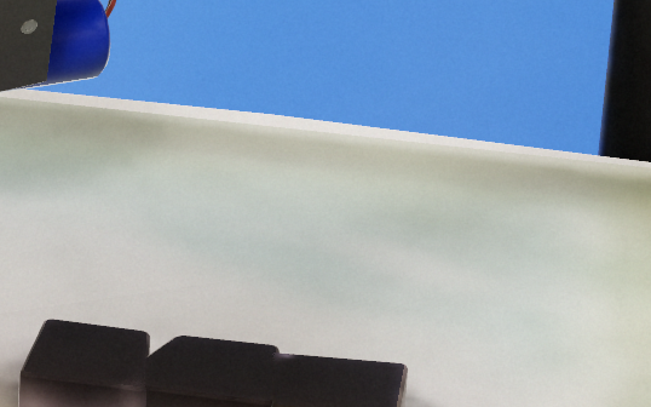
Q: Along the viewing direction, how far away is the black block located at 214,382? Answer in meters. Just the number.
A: 0.924
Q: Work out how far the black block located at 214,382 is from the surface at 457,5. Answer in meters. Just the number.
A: 0.820
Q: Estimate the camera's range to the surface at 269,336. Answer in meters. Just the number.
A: 0.963
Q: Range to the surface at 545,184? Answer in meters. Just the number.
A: 1.033
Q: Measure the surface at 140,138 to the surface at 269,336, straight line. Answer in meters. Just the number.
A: 0.092
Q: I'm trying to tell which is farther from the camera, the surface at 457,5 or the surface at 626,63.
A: surface at 457,5
